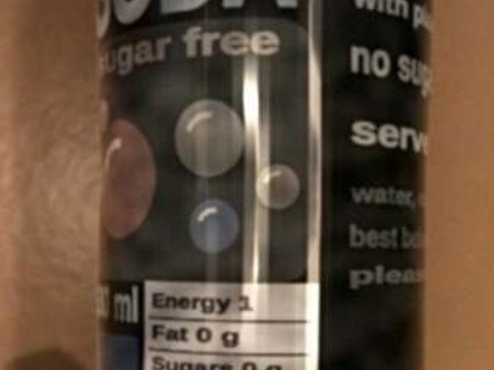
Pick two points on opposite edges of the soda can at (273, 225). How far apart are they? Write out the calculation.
Real span ≈ 6.0 cm
Edges: (98, 225), (426, 225)
Span in pixels = 426 − 98 = 328 px
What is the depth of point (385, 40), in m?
0.148
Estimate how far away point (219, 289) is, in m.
0.144
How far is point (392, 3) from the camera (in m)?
0.148
